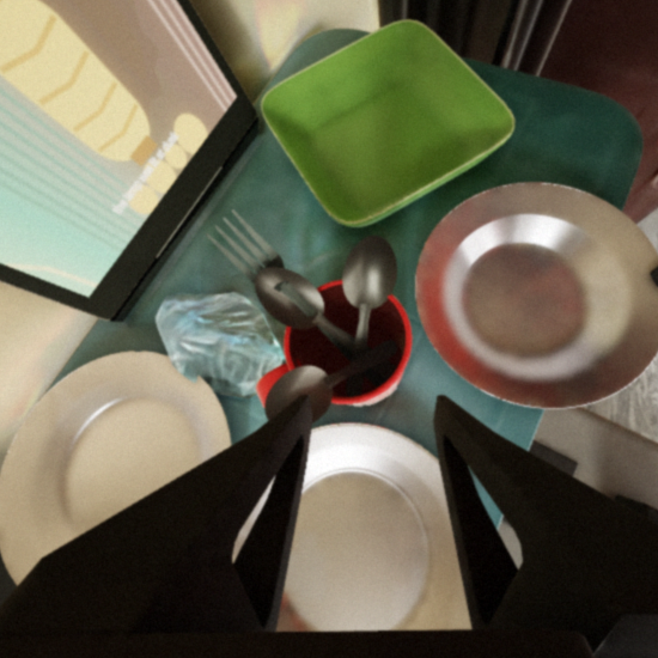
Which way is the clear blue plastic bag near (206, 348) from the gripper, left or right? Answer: Left.
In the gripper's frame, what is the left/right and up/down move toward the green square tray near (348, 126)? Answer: 2.5 cm to the left; 13.1 cm up.
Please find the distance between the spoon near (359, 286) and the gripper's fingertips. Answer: 10.6 cm.
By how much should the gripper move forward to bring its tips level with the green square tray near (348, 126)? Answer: 34.5 cm.
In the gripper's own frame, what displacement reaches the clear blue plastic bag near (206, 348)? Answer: 15.2 cm to the left; 5.9 cm down; 14.8 cm forward.
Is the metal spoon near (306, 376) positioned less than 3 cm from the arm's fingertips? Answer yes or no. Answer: No.
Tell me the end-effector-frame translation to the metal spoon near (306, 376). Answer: 4.0 cm to the left; 2.8 cm down; 6.0 cm forward.
